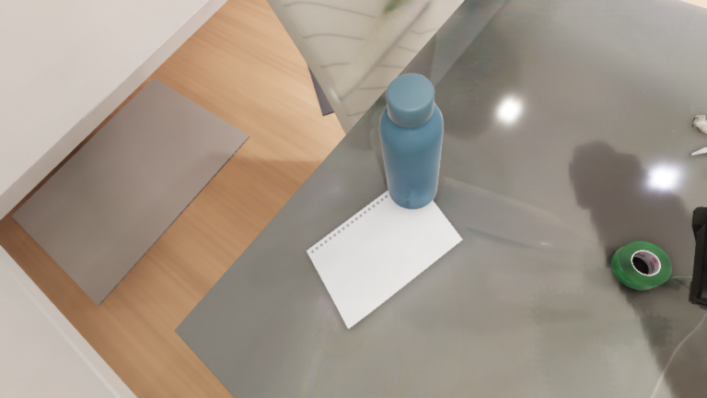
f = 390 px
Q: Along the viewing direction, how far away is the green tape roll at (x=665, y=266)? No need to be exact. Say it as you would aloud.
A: forty-five centimetres
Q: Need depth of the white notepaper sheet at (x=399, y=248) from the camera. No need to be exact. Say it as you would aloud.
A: fifty-three centimetres
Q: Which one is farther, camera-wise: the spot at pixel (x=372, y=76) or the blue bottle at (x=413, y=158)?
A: the spot at pixel (x=372, y=76)
